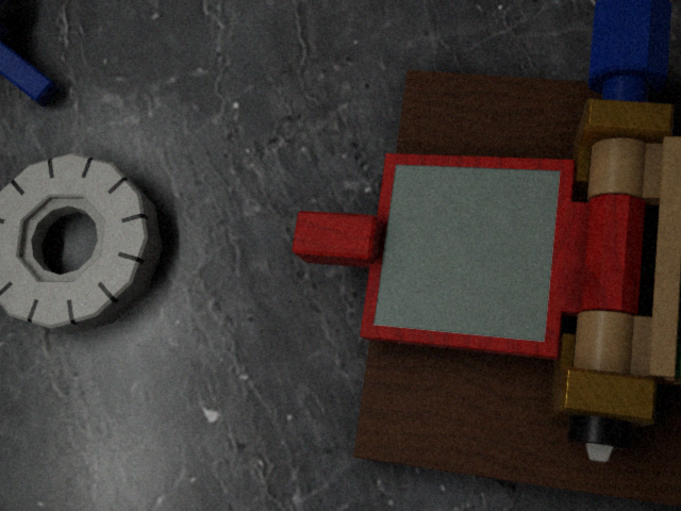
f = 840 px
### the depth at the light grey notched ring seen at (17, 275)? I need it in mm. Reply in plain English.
I'd estimate 296 millimeters.

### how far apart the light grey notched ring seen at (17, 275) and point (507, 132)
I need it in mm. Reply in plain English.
I'd say 176 millimeters.

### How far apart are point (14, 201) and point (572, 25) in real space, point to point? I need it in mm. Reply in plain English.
Somewhere around 211 millimeters.

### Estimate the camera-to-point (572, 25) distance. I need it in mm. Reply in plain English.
About 304 millimeters from the camera.

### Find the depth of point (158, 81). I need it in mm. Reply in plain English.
Approximately 325 millimeters.

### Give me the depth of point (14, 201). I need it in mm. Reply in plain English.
303 millimeters, roughly.

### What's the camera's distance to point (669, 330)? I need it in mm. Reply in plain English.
That's 222 millimeters.

